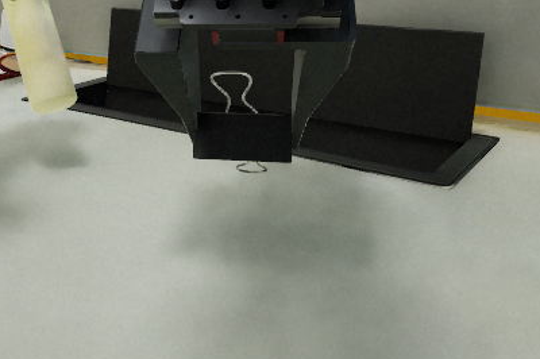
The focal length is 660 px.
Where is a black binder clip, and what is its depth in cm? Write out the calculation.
Position in the image: (215, 132)
Opposite edges: (197, 122), (291, 122)
Apparent span = 291 − 197 = 94 px
Real span ≈ 4.9 cm
Depth = focal length × real span / apparent span = 660 × 4.9 / 94 = 34.4 cm
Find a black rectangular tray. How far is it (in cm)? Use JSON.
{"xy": [452, 173], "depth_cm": 41.8}
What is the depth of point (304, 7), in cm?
28.1
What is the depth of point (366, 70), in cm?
53.0
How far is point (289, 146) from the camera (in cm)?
33.6
